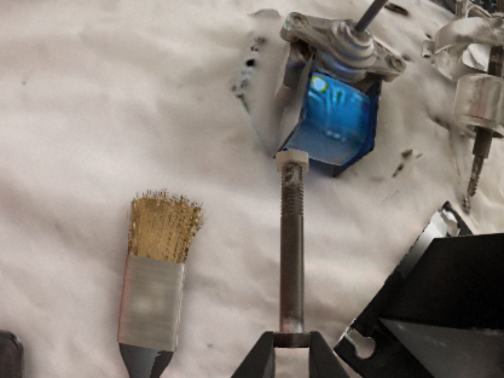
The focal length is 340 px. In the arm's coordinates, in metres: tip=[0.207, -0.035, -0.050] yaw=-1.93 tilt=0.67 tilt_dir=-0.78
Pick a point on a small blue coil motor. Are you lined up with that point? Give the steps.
Small blue coil motor: pixel (314, 81)
Spot straight below the gripper: (265, 330)
Offset right in the image ≈ 0.010 m
Offset up in the image ≈ 0.102 m
Image right, in the arm's axes = (cos(yaw), sin(yaw)) = (cos(-1.93), sin(-1.93)) = (-0.352, -0.936)
Image up, in the arm's axes = (-sin(yaw), cos(yaw)) = (0.936, -0.352)
Move = offset right × image right + offset up × image up = 0.010 × (-0.352, -0.936) + 0.102 × (0.936, -0.352) = (0.092, -0.045) m
Target = tip + move = (0.207, -0.035) + (0.092, -0.045) = (0.299, -0.080) m
Length of the move = √(0.092² + (-0.045)²) = 0.102 m
Lined up (within 0.02 m)? 0.102 ≥ 0.02, so no
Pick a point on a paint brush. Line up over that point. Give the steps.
Paint brush: pixel (148, 243)
Spot straight below the gripper: (265, 330)
Offset right in the image ≈ -0.050 m
Offset up in the image ≈ 0.035 m
Image right, in the arm's axes = (cos(yaw), sin(yaw)) = (cos(-1.93), sin(-1.93)) = (-0.352, -0.936)
Image up, in the arm's axes = (-sin(yaw), cos(yaw)) = (0.936, -0.352)
Move = offset right × image right + offset up × image up = -0.050 × (-0.352, -0.936) + 0.035 × (0.936, -0.352) = (0.050, 0.034) m
Target = tip + move = (0.207, -0.035) + (0.050, 0.034) = (0.257, -0.001) m
Length of the move = √(0.050² + 0.034²) = 0.060 m
Lined up before the move (within 0.02 m)? 0.060 ≥ 0.02, so no
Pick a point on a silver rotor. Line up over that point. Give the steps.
Silver rotor: pixel (476, 103)
Spot straight below the gripper: (265, 330)
Offset right in the image ≈ 0.107 m
Offset up in the image ≈ 0.114 m
Image right, in the arm's axes = (cos(yaw), sin(yaw)) = (cos(-1.93), sin(-1.93)) = (-0.352, -0.936)
Image up, in the arm's axes = (-sin(yaw), cos(yaw)) = (0.936, -0.352)
Move = offset right × image right + offset up × image up = 0.107 × (-0.352, -0.936) + 0.114 × (0.936, -0.352) = (0.069, -0.140) m
Target = tip + move = (0.207, -0.035) + (0.069, -0.140) = (0.276, -0.175) m
Length of the move = √(0.069² + (-0.140)²) = 0.156 m
Lined up before the move (within 0.02 m)? 0.156 ≥ 0.02, so no
